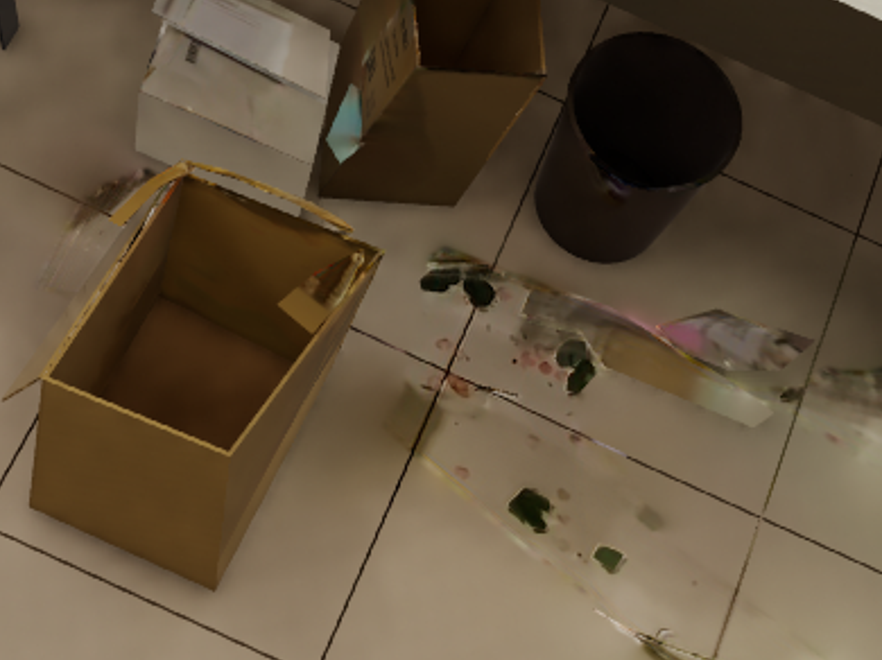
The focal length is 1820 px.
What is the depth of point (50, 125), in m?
2.789
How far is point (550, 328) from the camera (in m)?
2.785
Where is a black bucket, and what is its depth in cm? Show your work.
Position in the image: (659, 154)
Edges: (543, 226), (708, 56)
Span in the image = sqrt((708 - 543)**2 + (226 - 56)**2) = 237 px
Physical span ~ 37.3 cm
Distance = focal length * physical span / span in the image = 1820 * 37.3 / 237 = 286.4 cm
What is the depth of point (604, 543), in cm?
265.7
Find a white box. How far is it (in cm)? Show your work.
Position in the image: (249, 84)
Edges: (151, 54), (327, 97)
Span in the image = sqrt((327 - 151)**2 + (97 - 54)**2) = 181 px
Physical span ~ 26.4 cm
Distance = focal length * physical span / span in the image = 1820 * 26.4 / 181 = 265.5 cm
